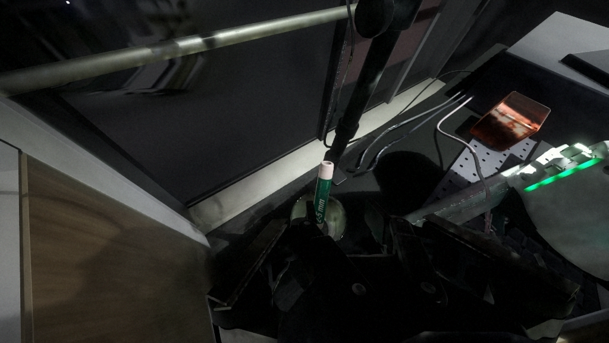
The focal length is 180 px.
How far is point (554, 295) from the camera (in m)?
0.07
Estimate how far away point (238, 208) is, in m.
1.19
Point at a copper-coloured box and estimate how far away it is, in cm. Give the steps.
Position in the image: (515, 107)
Endpoints: (496, 104), (525, 138)
Apparent span = √((525 - 496)² + (138 - 104)²) = 45 px
True span ≈ 8.2 cm
Depth = focal length × true span / apparent span = 180 × 8.2 / 45 = 32.8 cm
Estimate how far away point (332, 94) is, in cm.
119.0
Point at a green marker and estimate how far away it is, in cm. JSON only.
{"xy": [320, 206], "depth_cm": 22.6}
